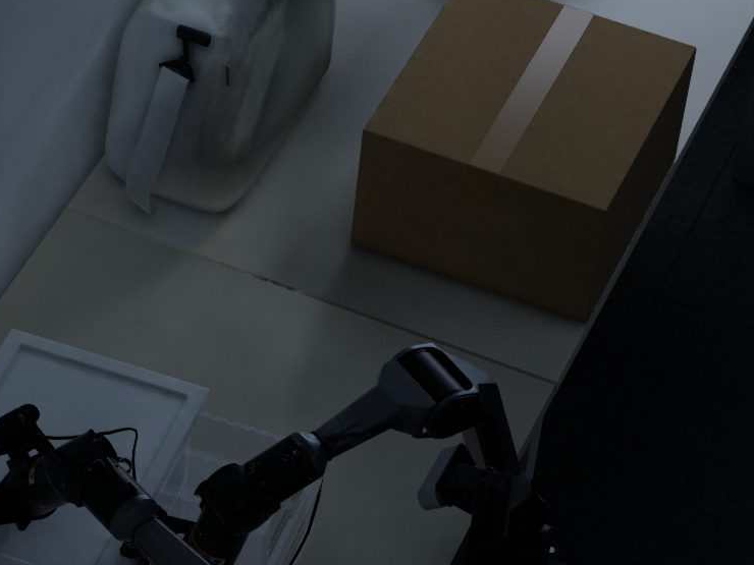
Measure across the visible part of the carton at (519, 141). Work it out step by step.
True span: about 40.9 cm
Edges: (470, 285), (567, 5)
Apparent span = sqrt((567 - 470)^2 + (285 - 5)^2) = 296 px
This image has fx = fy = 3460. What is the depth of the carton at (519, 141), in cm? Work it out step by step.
Distance from the camera = focal length * true span / apparent span = 3460 * 40.9 / 296 = 478.1 cm
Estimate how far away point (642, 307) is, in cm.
555.3
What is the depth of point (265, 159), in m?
4.595
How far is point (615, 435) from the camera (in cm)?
534.5
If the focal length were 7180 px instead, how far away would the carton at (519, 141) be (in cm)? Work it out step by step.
Distance from the camera = focal length * true span / apparent span = 7180 * 40.9 / 296 = 992.1 cm
